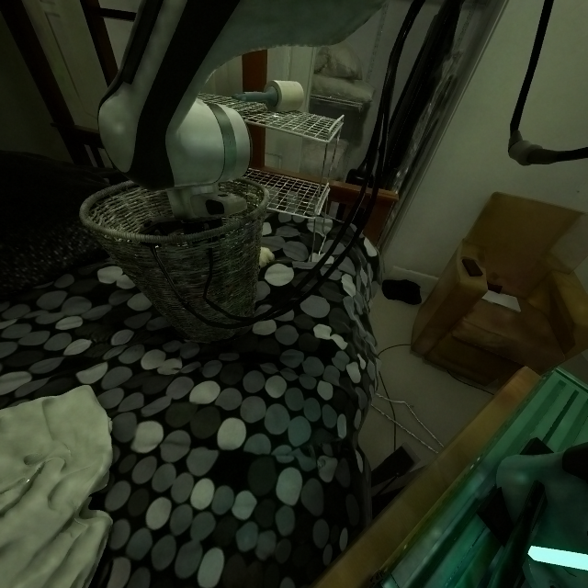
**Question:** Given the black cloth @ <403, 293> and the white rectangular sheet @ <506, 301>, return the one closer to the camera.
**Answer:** white rectangular sheet

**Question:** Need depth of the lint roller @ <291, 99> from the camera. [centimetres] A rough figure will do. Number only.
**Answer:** 60

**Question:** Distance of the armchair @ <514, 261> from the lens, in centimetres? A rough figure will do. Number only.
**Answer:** 127

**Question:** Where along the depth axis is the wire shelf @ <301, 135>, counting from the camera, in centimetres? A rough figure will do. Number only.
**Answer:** 50

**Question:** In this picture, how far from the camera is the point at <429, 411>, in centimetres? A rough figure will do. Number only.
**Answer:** 123

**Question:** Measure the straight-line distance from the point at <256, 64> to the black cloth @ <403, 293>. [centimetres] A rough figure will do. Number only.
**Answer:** 169

